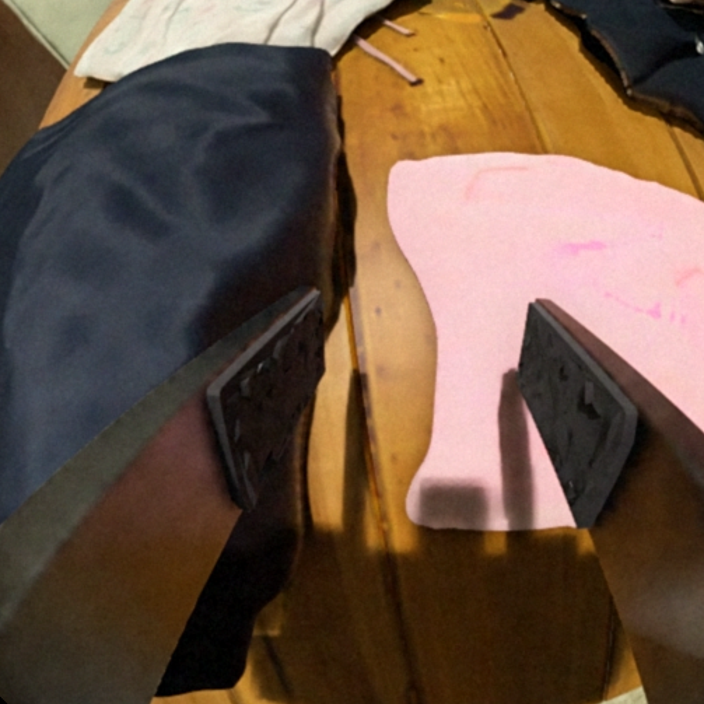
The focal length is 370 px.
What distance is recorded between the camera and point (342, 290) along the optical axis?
151 millimetres

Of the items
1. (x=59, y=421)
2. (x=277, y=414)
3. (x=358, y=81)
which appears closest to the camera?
(x=277, y=414)

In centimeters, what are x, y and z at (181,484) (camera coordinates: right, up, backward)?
(-2.0, -1.5, -3.9)

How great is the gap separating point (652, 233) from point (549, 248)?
5.7 centimetres

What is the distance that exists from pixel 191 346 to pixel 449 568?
12.9 centimetres

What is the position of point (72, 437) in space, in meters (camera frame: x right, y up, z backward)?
(-0.086, -0.026, -0.090)

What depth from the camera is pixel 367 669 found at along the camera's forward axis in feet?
0.424

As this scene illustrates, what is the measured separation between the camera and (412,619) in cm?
13.0

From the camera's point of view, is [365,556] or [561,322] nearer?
[561,322]

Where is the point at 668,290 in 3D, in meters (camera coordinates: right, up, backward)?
(0.135, 0.026, -0.118)

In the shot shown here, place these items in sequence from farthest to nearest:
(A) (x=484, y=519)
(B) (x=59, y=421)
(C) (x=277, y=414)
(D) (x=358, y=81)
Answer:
(D) (x=358, y=81), (A) (x=484, y=519), (B) (x=59, y=421), (C) (x=277, y=414)

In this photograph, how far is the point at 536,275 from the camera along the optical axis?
0.422ft

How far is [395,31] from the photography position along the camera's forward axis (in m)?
0.168

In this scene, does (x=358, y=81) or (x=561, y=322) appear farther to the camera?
(x=358, y=81)

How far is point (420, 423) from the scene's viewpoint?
14.0cm

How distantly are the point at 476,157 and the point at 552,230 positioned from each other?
47 millimetres

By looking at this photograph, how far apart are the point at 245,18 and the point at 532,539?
0.301 metres

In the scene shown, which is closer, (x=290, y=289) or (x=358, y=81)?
(x=290, y=289)

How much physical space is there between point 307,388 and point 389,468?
73 mm

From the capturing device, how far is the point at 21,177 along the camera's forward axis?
0.145 meters

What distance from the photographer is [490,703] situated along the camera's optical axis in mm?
116

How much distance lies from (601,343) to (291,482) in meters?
0.112

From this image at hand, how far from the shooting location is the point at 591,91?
14.4 cm
